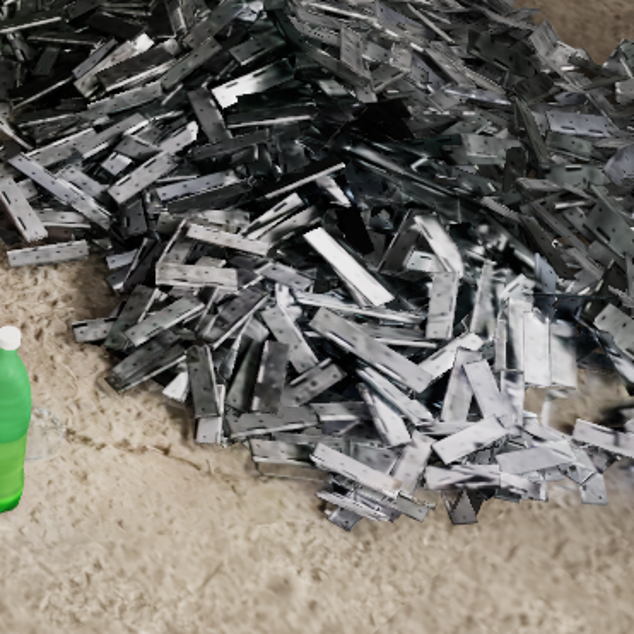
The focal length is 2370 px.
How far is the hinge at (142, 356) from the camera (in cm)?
357.1
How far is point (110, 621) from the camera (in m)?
3.079
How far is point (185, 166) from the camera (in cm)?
370.3
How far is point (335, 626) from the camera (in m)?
3.107
